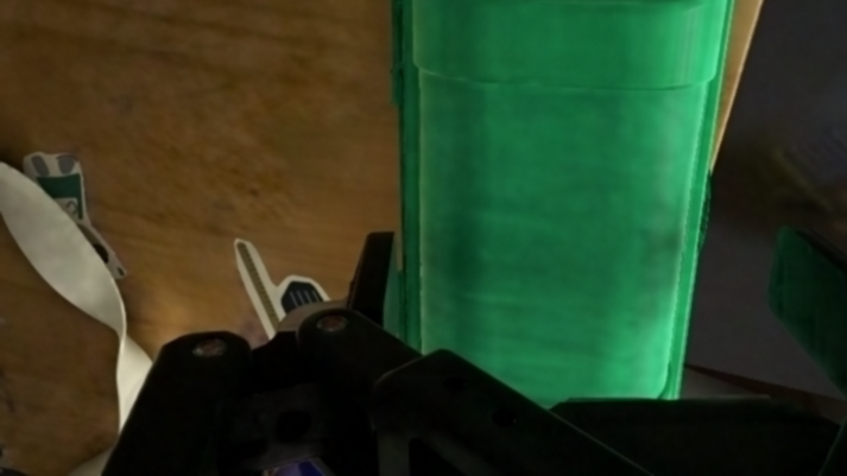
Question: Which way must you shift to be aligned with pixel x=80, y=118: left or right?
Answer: left

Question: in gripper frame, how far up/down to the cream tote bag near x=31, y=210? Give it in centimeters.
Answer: down 3

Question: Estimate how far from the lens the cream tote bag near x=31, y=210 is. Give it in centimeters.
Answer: 28

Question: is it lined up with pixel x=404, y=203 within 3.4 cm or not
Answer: no

